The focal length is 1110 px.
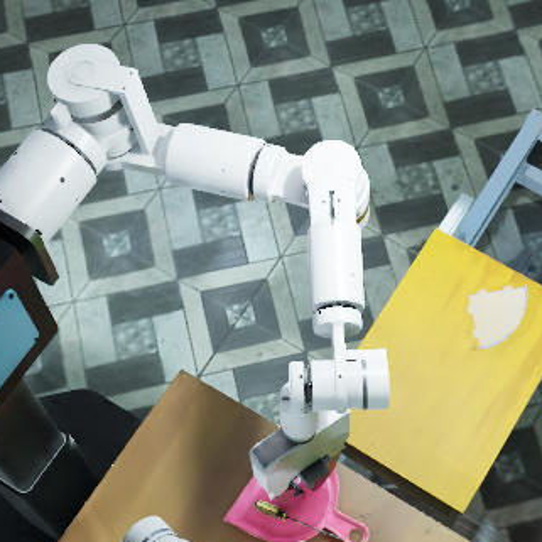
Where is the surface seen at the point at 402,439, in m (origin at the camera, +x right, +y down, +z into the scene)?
(0.238, 0.305, 1.978)

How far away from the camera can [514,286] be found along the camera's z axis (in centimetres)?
208.9

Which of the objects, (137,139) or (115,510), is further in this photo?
(115,510)

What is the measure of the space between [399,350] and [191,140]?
0.64 m

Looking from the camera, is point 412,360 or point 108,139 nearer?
point 108,139

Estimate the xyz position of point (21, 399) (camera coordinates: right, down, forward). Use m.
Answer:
(-0.395, 0.204, 1.767)

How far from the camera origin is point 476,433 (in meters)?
1.98

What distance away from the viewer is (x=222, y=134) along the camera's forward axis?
1643mm

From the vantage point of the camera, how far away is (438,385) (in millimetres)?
2016

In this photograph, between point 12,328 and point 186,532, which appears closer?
point 12,328

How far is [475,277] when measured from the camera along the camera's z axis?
6.885ft

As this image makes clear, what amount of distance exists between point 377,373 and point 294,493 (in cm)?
45.1

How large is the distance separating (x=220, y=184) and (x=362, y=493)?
585 millimetres

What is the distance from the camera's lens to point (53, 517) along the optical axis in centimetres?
217.8

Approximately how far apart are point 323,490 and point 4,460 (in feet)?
1.74

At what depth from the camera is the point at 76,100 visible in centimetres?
155.8

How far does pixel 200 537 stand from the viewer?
181.1 cm
